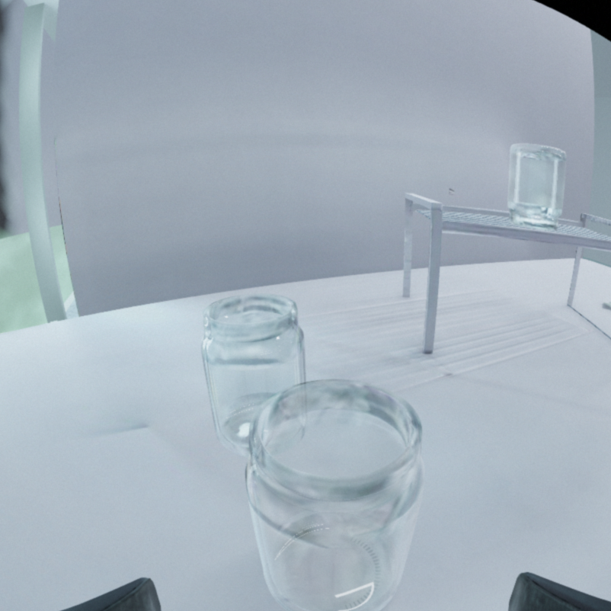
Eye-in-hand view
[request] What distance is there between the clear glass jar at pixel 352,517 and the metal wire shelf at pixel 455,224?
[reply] 0.35 metres
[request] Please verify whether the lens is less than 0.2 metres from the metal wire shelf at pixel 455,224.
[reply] no
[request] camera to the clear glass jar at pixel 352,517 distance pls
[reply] 0.12 metres
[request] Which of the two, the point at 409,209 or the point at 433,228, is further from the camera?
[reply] the point at 409,209
